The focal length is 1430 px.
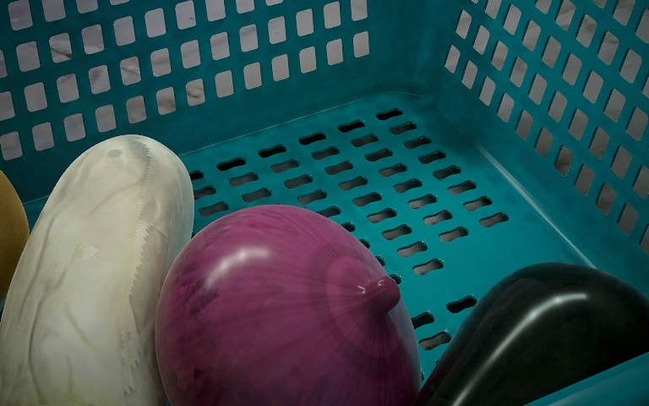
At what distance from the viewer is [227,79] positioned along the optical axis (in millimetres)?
512

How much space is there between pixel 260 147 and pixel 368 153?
3.6cm

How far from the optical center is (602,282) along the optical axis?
1.112 ft

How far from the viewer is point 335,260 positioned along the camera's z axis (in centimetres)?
34.4

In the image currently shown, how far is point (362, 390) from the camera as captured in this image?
33.4cm

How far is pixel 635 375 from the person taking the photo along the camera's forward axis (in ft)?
0.846

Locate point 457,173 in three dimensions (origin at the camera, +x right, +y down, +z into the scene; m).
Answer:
(0.043, -0.009, 0.466)

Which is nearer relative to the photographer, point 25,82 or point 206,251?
point 206,251

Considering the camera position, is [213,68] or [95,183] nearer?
[95,183]

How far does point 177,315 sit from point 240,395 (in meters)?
0.025

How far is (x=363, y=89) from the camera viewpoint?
0.497 metres

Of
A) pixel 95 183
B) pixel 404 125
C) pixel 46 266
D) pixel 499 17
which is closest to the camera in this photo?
pixel 46 266

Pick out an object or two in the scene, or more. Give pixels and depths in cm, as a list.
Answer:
- teal plastic basket [528, 194]: 45.7 cm

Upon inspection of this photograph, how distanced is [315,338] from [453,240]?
0.395 feet

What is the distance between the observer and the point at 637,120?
0.501m

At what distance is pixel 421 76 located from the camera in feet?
1.635

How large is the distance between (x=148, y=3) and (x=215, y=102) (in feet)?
0.143

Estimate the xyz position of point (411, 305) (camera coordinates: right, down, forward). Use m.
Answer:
(0.025, 0.030, 0.417)
